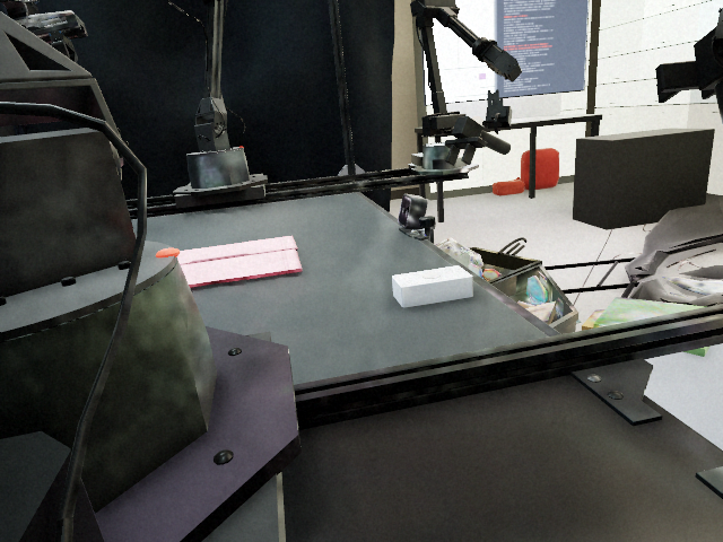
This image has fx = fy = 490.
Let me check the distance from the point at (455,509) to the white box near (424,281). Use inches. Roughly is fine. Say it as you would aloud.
Ten inches
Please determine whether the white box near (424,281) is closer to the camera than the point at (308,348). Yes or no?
No
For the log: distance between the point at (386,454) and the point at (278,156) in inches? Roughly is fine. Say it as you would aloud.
Forty-four inches
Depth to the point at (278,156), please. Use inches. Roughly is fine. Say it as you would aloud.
Fifty-one inches
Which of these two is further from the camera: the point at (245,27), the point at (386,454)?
The point at (245,27)
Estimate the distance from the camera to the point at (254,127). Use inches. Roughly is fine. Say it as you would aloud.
Forty-nine inches
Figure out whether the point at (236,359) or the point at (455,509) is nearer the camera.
The point at (455,509)
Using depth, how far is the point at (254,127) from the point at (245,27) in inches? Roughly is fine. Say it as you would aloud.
Nine inches
